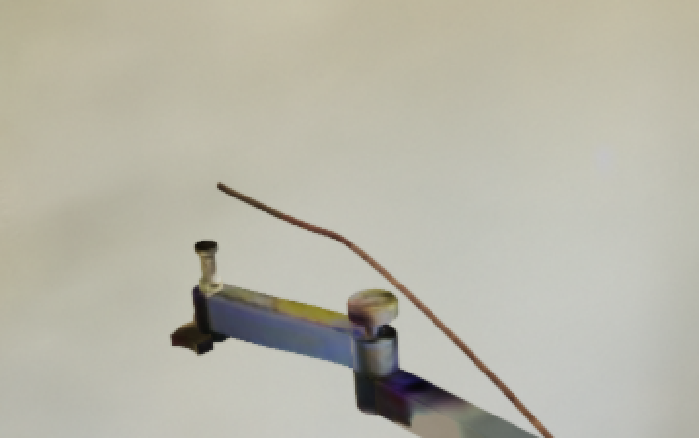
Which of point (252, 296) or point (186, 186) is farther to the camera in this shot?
point (186, 186)

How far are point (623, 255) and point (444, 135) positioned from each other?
0.37 metres

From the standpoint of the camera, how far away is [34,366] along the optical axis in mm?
1306

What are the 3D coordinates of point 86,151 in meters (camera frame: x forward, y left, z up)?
(1.278, 0.233, 0.060)

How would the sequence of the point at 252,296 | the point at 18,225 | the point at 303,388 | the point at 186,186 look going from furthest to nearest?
the point at 303,388 > the point at 186,186 > the point at 18,225 > the point at 252,296

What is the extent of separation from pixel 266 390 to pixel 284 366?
0.03 meters

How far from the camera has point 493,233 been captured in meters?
1.62

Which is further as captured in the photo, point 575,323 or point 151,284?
point 575,323

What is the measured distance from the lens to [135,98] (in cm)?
129.4

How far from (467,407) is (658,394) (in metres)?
1.21

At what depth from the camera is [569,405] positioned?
179.5 centimetres

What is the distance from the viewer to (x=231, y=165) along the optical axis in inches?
54.22

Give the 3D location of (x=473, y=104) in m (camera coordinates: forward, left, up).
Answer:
(1.550, -0.135, 0.124)

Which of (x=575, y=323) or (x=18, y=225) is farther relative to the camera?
(x=575, y=323)

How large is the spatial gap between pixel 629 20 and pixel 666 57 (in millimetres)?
90

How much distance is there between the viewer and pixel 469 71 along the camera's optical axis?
1.53m

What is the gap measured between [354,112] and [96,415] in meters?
0.39

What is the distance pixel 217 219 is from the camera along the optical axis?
1.39 metres

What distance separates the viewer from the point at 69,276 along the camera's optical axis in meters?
1.30

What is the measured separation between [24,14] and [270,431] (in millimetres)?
525

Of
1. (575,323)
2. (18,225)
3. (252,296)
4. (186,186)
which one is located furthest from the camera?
(575,323)

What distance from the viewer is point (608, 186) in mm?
1725

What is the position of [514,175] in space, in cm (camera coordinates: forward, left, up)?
(161.9, -18.8, 5.0)
